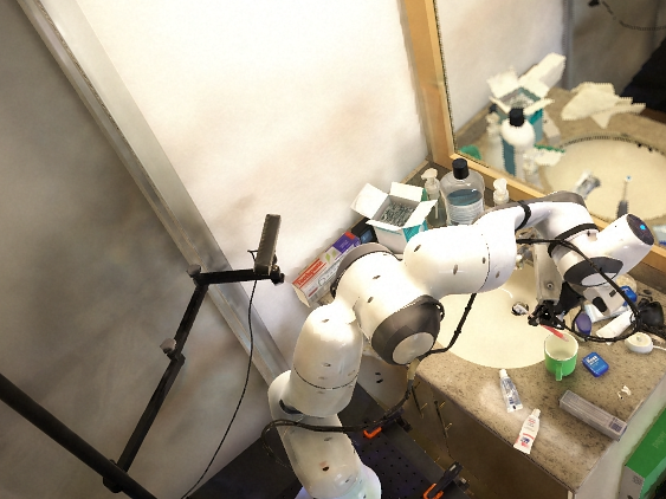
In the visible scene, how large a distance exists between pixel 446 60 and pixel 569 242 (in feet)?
2.354

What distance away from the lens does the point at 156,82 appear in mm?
1286

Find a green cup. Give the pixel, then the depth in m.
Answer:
(562, 363), 1.447 m

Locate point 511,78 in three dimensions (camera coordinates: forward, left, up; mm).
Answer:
(1504, -423, 405)

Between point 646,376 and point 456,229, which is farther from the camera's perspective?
point 646,376

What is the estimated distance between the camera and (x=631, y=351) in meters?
1.497

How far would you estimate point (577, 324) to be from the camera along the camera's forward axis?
4.975 feet

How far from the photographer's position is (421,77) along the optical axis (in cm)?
173.4

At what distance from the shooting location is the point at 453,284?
980 millimetres

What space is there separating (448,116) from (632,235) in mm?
783

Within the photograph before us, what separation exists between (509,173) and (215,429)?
1.217m

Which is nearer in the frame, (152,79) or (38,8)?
(38,8)

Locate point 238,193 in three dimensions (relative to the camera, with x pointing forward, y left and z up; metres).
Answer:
(1.555, 0.223, 0.134)

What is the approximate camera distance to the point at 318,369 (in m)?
1.012

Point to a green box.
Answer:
(651, 470)

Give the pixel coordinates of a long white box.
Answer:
[601, 425]

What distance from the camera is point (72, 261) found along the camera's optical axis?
1.489 meters

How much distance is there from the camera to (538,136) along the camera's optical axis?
156.4 cm

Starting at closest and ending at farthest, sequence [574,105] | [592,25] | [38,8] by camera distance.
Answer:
1. [38,8]
2. [592,25]
3. [574,105]

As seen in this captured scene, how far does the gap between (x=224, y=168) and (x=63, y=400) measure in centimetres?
71.0
